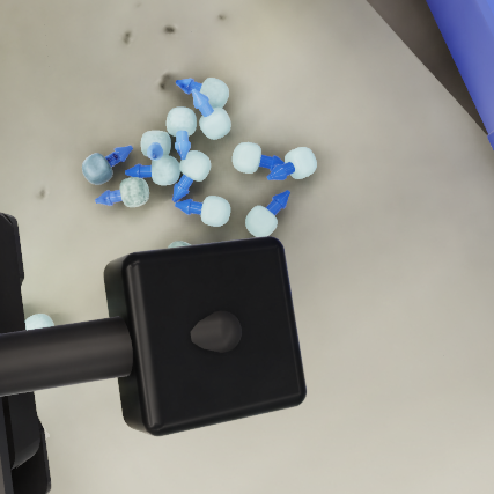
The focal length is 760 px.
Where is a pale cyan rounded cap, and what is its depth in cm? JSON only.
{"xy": [247, 155], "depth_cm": 31.4}
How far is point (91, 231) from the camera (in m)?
0.328
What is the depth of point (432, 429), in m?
0.310
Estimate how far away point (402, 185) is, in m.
0.318
